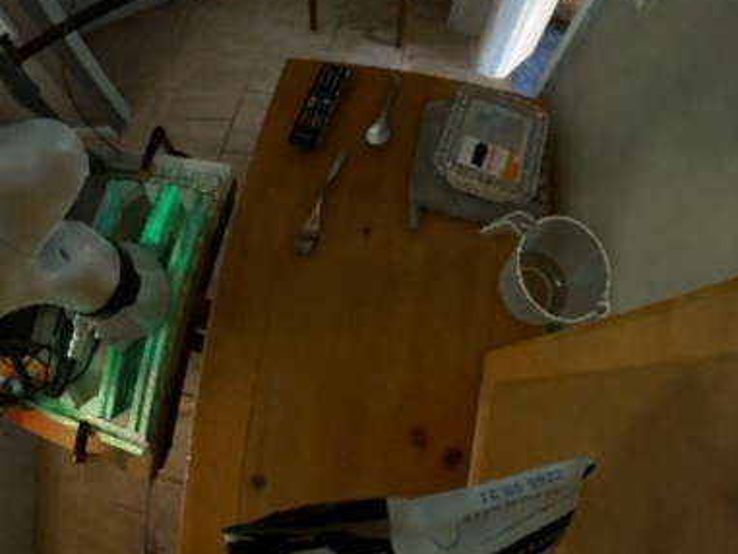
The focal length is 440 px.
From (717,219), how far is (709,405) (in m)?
0.203

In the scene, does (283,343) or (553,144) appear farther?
(553,144)

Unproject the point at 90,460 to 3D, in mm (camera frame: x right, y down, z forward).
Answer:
(-487, 300, 596)

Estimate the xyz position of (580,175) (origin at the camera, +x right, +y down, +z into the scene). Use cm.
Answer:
(32.4, -16.4, 60.9)

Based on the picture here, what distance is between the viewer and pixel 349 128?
0.665 metres

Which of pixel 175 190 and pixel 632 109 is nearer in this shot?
pixel 632 109

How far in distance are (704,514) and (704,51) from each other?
16.49 inches

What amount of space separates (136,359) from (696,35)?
92.1cm

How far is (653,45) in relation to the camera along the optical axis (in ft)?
1.310

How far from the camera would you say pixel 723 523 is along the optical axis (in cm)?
14.4

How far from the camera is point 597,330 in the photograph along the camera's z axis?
31.9 cm

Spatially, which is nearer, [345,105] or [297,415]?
[297,415]

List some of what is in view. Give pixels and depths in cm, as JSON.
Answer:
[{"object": "silver fork", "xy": [314, 221], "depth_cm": 61.5}, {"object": "clear plastic jug", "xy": [556, 276], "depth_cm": 60.1}, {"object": "black remote", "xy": [316, 97], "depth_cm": 65.6}]

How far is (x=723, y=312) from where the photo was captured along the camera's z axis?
0.613 ft

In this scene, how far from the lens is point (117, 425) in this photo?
0.617m

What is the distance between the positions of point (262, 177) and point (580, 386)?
1.704 feet

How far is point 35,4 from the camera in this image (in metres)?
0.938

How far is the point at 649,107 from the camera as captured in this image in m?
0.414
